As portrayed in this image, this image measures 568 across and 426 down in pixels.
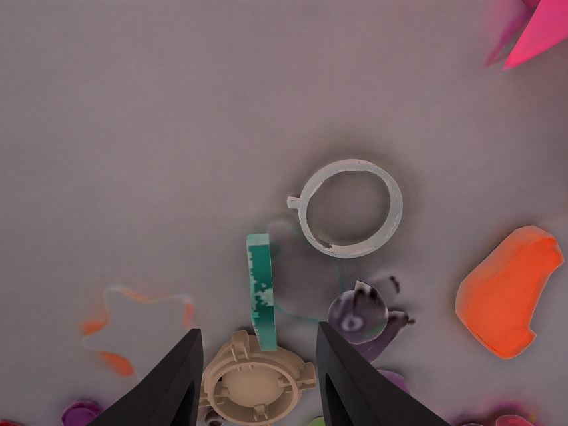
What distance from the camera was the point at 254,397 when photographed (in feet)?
0.56

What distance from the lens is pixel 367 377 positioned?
0.234ft

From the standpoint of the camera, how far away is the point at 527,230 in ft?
0.48

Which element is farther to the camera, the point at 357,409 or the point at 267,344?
the point at 267,344

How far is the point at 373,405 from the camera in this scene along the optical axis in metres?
0.06

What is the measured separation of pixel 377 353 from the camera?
15.4 cm

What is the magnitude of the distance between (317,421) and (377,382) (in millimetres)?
146

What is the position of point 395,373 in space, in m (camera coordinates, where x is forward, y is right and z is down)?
(0.181, 0.060, 0.086)

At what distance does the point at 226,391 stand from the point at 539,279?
0.513 feet

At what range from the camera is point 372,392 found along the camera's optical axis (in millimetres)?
66

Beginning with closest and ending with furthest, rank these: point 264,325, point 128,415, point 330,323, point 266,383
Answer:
point 128,415 → point 264,325 → point 330,323 → point 266,383

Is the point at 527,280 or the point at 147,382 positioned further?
the point at 527,280

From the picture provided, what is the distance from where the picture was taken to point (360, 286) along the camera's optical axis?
5.44 inches

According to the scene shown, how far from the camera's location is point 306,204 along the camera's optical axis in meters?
0.13

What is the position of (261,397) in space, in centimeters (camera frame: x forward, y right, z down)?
(17.2, -1.2, 9.7)

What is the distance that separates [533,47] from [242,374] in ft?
0.56

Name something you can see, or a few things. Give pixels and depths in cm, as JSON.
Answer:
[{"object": "white ring", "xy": [394, 217], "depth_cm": 13.8}]
